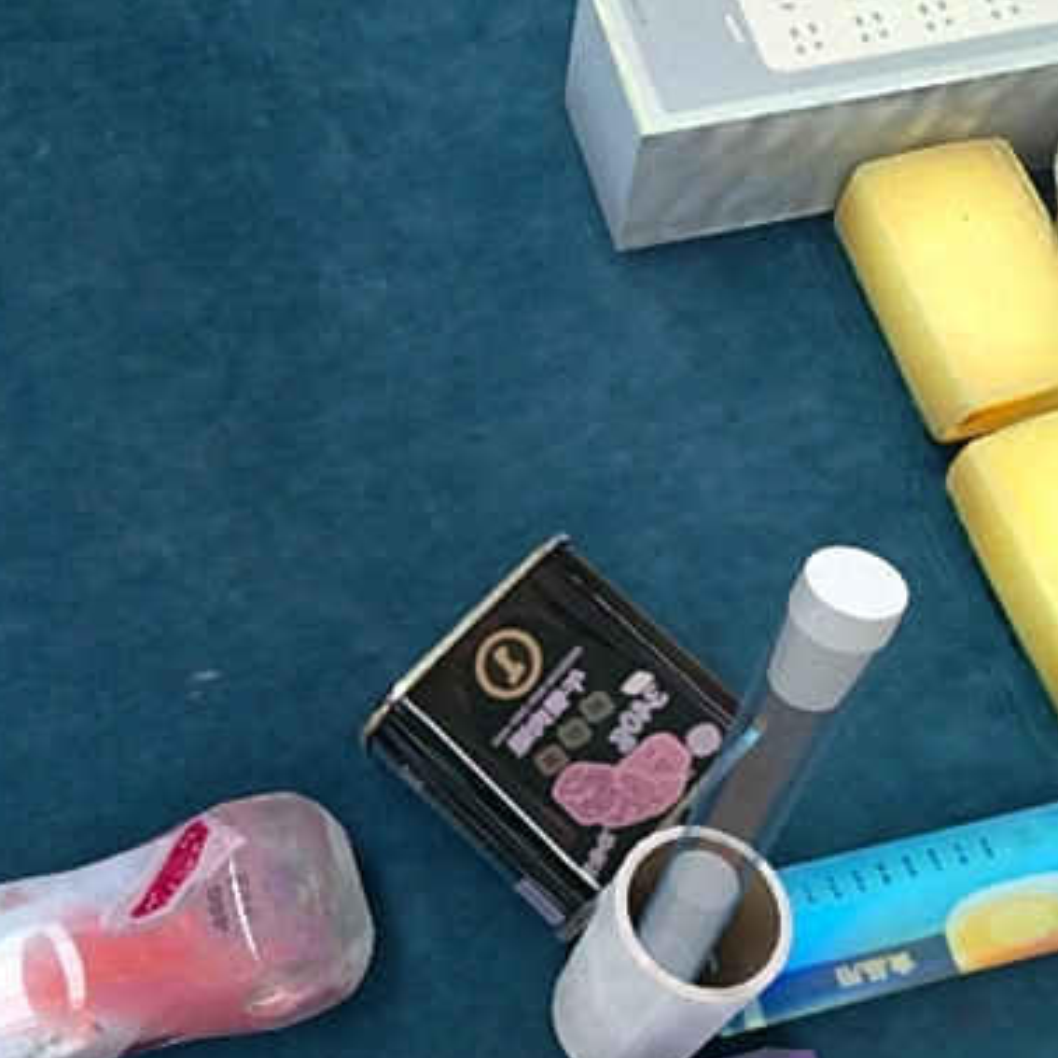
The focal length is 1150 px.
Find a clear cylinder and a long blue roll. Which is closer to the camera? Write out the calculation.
Clear cylinder: at (782, 689), depth ≈ 23.5 cm
Long blue roll: at (997, 911), depth ≈ 35.1 cm
Comparison: 23.5 < 35.1
Answer: clear cylinder
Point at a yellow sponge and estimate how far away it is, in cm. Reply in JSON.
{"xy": [939, 272], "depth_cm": 43.0}
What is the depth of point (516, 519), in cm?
43.1
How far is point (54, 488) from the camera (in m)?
0.43
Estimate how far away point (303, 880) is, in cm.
32.6
